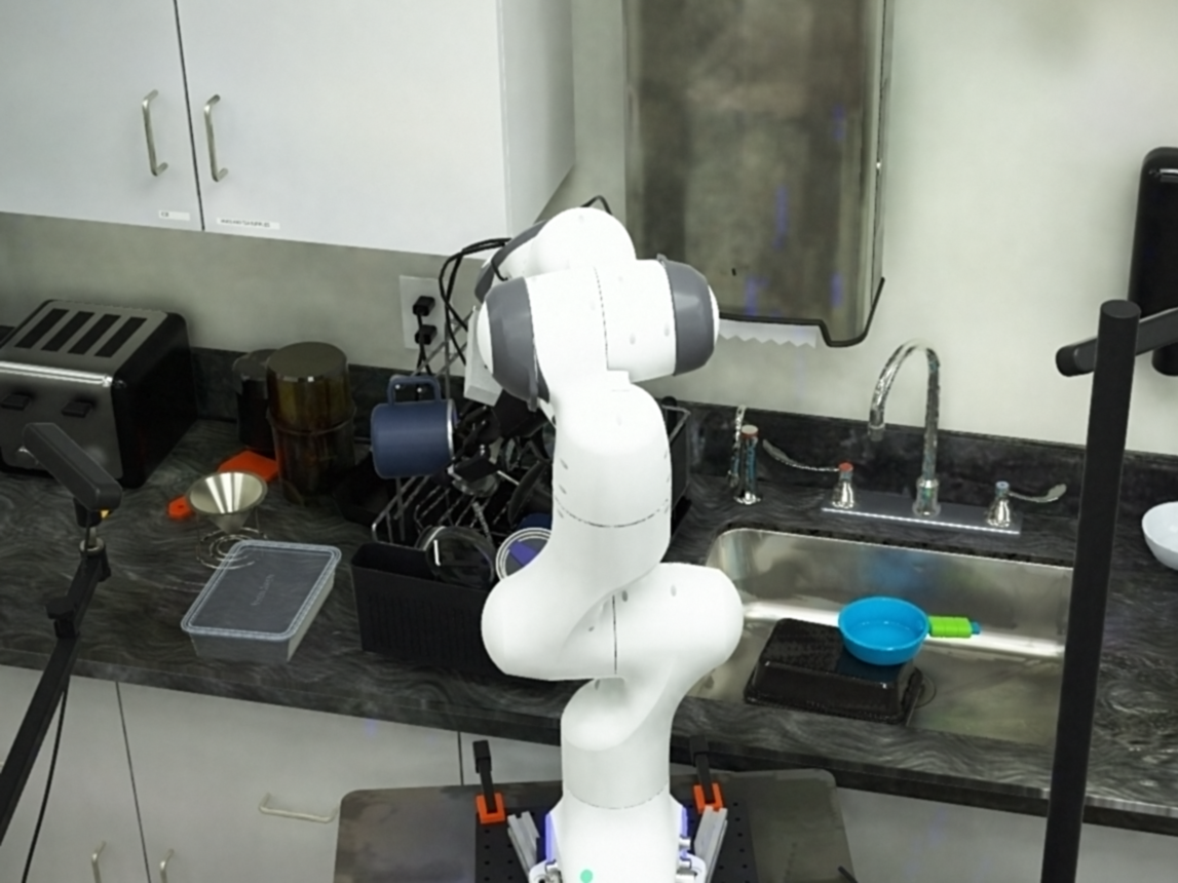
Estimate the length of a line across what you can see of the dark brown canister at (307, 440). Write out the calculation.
True size ≈ 10.9 cm
Opposite edges: (274, 443), (354, 438)
Apparent size = √((354 - 274)² + (443 - 438)²) = 80 px
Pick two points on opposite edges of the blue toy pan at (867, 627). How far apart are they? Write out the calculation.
True size ≈ 18.7 cm
Opposite edges: (840, 630), (979, 630)
Apparent size = 979 - 840 = 139 px
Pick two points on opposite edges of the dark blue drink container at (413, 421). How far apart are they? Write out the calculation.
True size ≈ 11.8 cm
Opposite edges: (410, 377), (417, 476)
Apparent size = √((417 - 410)² + (476 - 377)²) = 99 px
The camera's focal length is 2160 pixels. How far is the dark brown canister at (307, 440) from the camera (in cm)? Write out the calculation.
Distance from the camera = focal length × true size / apparent size = 2160 × 10.9 / 80 = 294.3 cm
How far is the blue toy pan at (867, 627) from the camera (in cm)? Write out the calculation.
Distance from the camera = focal length × true size / apparent size = 2160 × 18.7 / 139 = 290.6 cm
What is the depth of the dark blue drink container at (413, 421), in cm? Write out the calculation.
Distance from the camera = focal length × true size / apparent size = 2160 × 11.8 / 99 = 257.5 cm
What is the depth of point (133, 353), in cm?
299.3
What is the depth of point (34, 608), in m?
2.788
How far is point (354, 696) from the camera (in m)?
2.634
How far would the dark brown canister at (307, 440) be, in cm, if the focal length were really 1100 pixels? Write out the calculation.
Distance from the camera = focal length × true size / apparent size = 1100 × 10.9 / 80 = 149.9 cm
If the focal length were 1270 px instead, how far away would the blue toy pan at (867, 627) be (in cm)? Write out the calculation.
Distance from the camera = focal length × true size / apparent size = 1270 × 18.7 / 139 = 170.9 cm
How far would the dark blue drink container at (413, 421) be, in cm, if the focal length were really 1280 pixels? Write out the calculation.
Distance from the camera = focal length × true size / apparent size = 1280 × 11.8 / 99 = 152.6 cm
